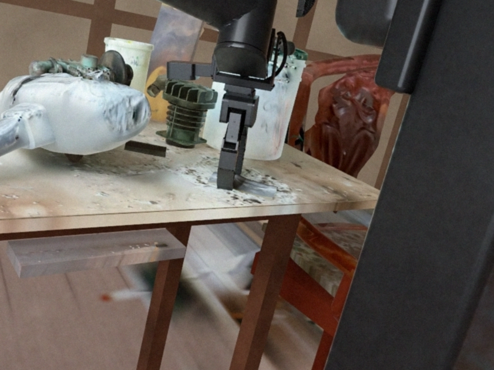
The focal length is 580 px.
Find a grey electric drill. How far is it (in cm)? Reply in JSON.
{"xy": [100, 108], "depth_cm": 73.7}
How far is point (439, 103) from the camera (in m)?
0.649
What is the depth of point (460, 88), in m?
0.631
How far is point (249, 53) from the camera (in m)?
0.819
